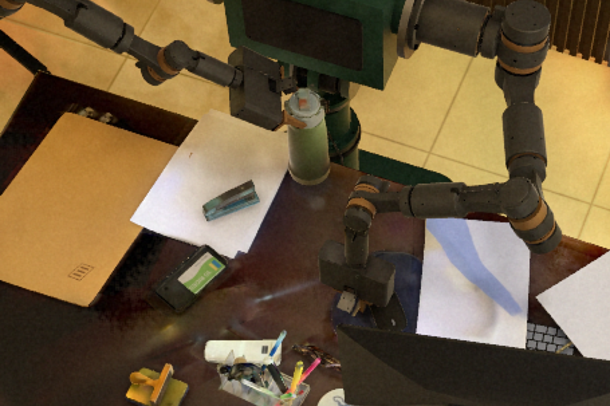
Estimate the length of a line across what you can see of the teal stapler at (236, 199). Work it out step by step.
True span: about 11.0 cm
Edge pixels: (205, 215), (254, 191)
Span in the image = sqrt((254 - 205)^2 + (215 - 191)^2) = 55 px
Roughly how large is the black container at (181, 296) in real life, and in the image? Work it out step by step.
True span: about 14.7 cm
Edge pixels: (165, 302), (219, 253)
Span in the image = sqrt((219 - 165)^2 + (302 - 253)^2) = 73 px
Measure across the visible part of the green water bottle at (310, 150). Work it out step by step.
True span: about 7.9 cm
Edge pixels: (288, 153), (328, 149)
Span in the image = sqrt((328 - 288)^2 + (153 - 149)^2) = 40 px
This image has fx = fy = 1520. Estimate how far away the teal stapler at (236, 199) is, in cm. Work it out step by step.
Distance from the camera = focal length * true span / span in the image = 1520 * 11.0 / 55 = 304.0 cm
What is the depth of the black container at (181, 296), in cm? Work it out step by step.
Distance from the camera = focal length * true span / span in the image = 1520 * 14.7 / 73 = 306.1 cm
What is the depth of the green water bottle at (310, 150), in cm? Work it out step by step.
Distance from the camera = focal length * true span / span in the image = 1520 * 7.9 / 40 = 300.2 cm
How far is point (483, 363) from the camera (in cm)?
244.8
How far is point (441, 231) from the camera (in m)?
3.032
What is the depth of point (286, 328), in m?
2.945
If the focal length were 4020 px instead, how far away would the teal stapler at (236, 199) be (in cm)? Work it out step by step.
Distance from the camera = focal length * true span / span in the image = 4020 * 11.0 / 55 = 804.0 cm
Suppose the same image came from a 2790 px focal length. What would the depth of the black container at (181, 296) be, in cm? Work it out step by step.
Distance from the camera = focal length * true span / span in the image = 2790 * 14.7 / 73 = 561.8 cm
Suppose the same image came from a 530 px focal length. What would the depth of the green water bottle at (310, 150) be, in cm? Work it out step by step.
Distance from the camera = focal length * true span / span in the image = 530 * 7.9 / 40 = 104.7 cm
